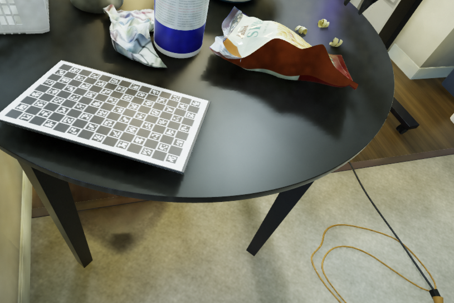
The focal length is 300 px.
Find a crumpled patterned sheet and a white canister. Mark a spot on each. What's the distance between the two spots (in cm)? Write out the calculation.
Crumpled patterned sheet: at (129, 43), depth ≈ 62.5 cm
White canister: at (181, 0), depth ≈ 54.4 cm
Gap in the image plane ≈ 11.7 cm
Depth gap = 62.5 - 54.4 = 8.1 cm
Straight-line distance = √(gap in the image plane² + depth gap²) = √(11.7² + 8.1²) = 14.2 cm
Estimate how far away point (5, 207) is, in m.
0.99
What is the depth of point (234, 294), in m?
1.15
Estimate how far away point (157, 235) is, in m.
1.24
